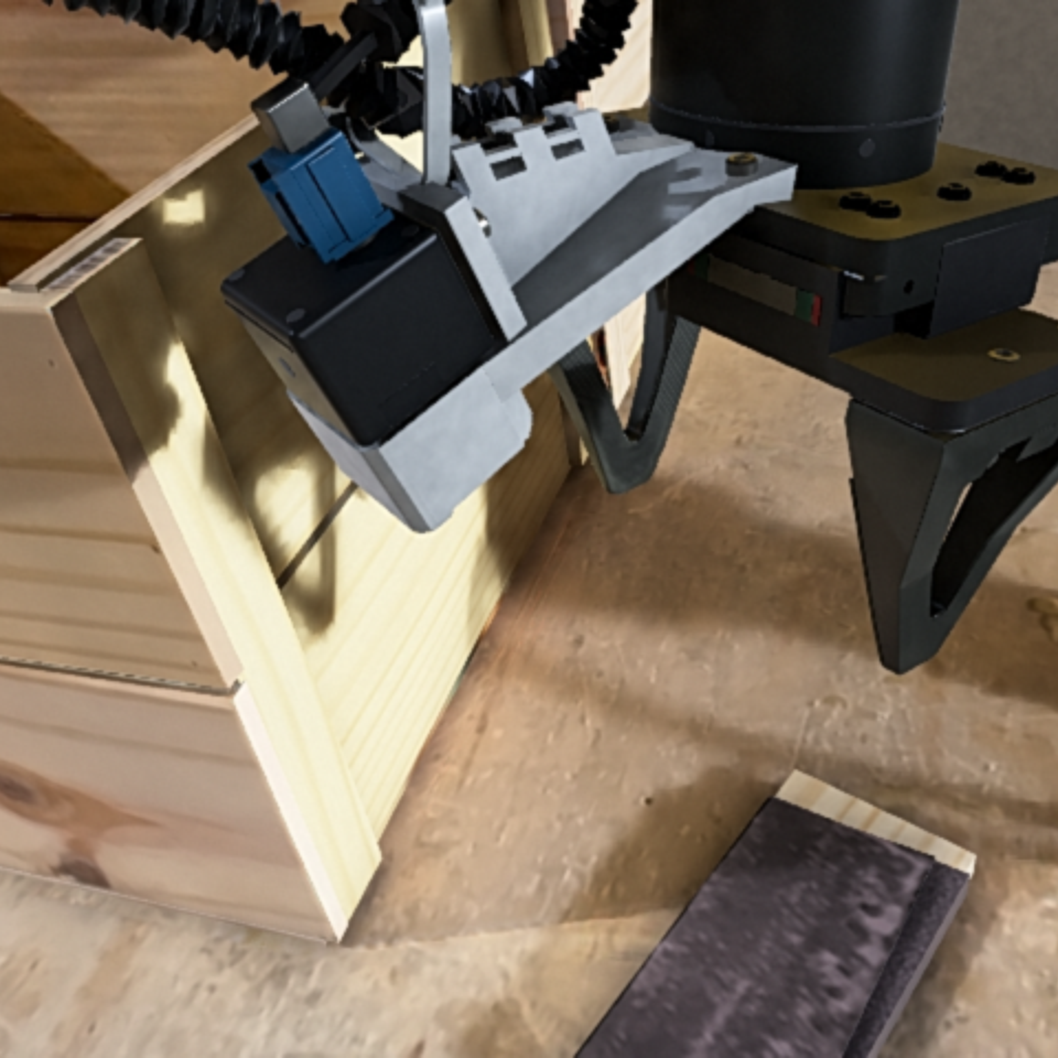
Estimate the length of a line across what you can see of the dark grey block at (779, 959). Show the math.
Real size ~ 6.8 cm
Opposite edges: (694, 895), (885, 1039)
Size in the image = sqrt((885 - 694)**2 + (1039 - 895)**2) = 239 px
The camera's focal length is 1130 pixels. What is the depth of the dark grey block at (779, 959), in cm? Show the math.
Depth = focal length * real size / size in the image = 1130 * 6.8 / 239 = 32.2 cm
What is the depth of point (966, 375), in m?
0.18
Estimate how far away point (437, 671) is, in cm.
43.1
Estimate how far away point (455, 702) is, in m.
0.45
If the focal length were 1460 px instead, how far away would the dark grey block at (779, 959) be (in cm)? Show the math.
Depth = focal length * real size / size in the image = 1460 * 6.8 / 239 = 41.5 cm
